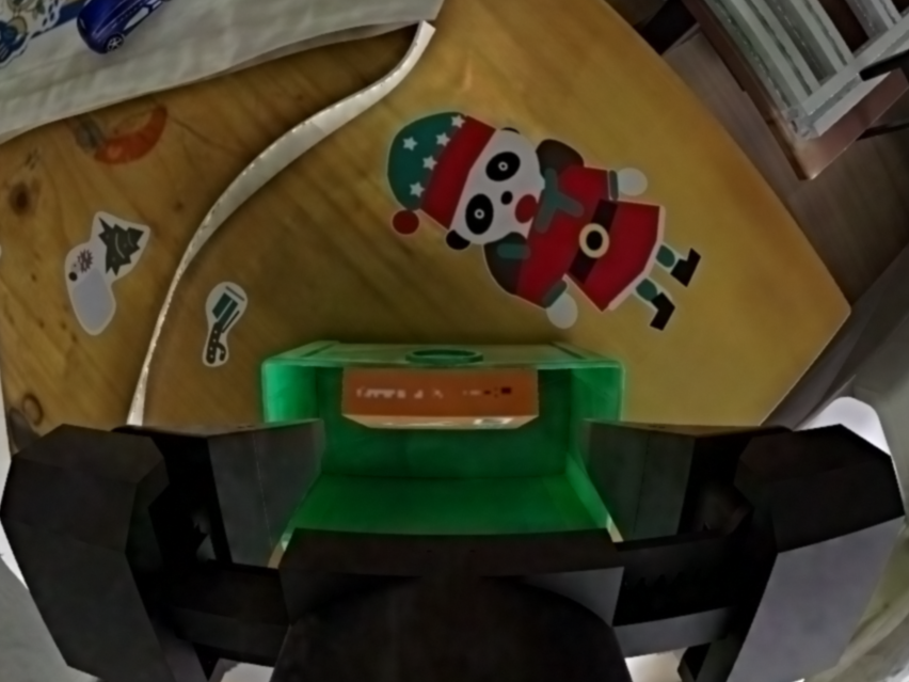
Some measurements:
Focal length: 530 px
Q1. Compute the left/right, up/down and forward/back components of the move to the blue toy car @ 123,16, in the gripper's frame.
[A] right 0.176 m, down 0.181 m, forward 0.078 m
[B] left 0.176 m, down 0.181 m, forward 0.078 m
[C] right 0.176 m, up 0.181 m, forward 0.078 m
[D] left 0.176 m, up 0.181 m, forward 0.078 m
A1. D

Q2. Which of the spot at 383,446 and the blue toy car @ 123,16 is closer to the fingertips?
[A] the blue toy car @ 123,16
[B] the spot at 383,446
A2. B

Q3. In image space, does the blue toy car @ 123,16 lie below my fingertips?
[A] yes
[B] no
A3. B

